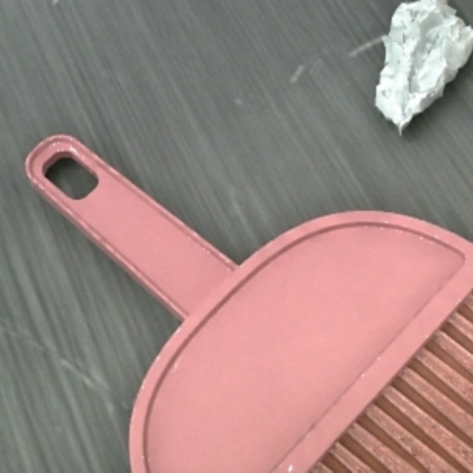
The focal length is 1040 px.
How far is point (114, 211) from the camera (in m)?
0.323
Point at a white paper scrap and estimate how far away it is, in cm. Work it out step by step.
Pixel: (436, 55)
Edges: (376, 91), (456, 17)
Size in pixels = sqrt((456 - 376)^2 + (91 - 17)^2) = 109 px
Actual size: about 3.5 cm
Distance = focal length * actual size / size in pixels = 1040 * 3.5 / 109 = 33.4 cm
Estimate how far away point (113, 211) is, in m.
0.323
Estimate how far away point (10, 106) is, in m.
0.360
